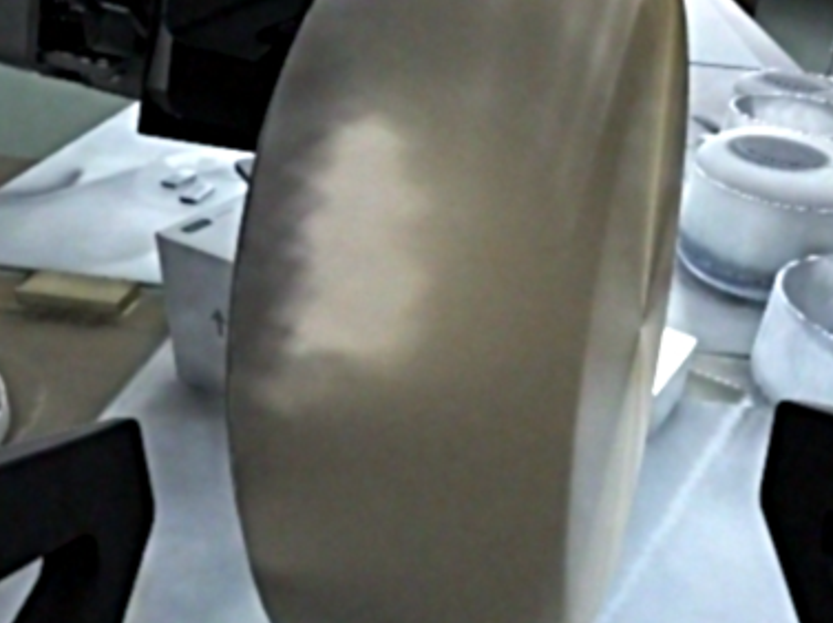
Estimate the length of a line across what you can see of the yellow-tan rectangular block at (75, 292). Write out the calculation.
Physical size ≈ 8.1 cm
Opposite edges: (20, 285), (135, 300)
Apparent size = √((135 - 20)² + (300 - 285)²) = 116 px
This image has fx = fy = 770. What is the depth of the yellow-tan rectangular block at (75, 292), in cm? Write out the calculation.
Distance = focal length × physical size / apparent size = 770 × 8.1 / 116 = 53.8 cm
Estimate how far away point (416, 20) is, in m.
0.085
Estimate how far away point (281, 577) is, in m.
0.093
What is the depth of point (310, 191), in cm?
8.1
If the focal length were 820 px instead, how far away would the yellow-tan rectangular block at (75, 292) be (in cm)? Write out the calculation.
Distance = focal length × physical size / apparent size = 820 × 8.1 / 116 = 57.3 cm
